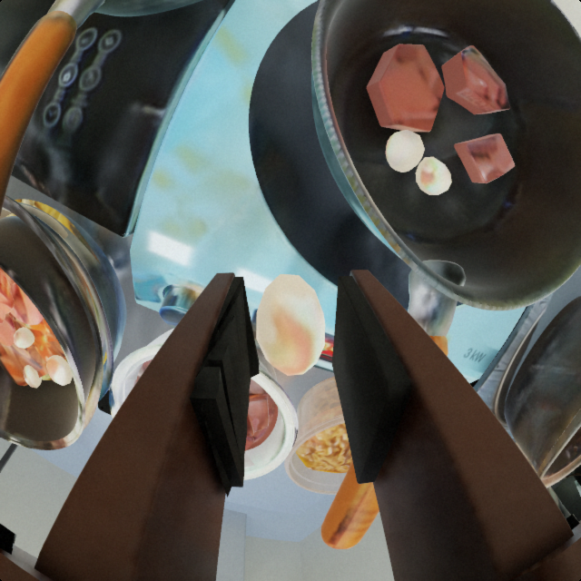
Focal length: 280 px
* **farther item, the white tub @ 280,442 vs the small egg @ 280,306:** white tub
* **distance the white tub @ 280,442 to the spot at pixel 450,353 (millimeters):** 172
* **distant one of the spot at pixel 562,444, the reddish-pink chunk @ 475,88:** spot at pixel 562,444
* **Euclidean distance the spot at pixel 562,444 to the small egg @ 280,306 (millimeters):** 289
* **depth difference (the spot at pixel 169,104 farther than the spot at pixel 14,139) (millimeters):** 74
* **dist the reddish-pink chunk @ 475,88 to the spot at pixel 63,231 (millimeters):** 302
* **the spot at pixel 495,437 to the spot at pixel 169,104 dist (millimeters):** 200
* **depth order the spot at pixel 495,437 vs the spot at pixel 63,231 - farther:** spot at pixel 63,231
